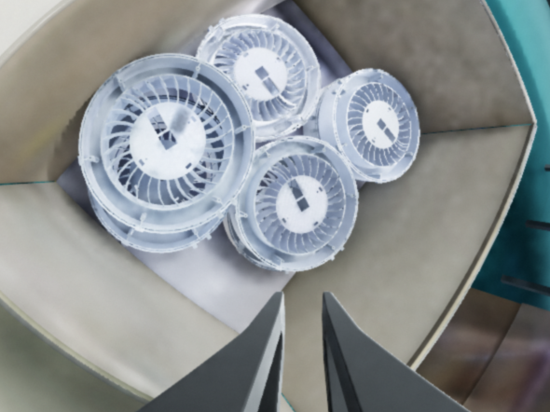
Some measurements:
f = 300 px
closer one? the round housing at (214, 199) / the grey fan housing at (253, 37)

The round housing

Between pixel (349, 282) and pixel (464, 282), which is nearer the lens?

Pixel (464, 282)

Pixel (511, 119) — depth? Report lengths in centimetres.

29.1 centimetres

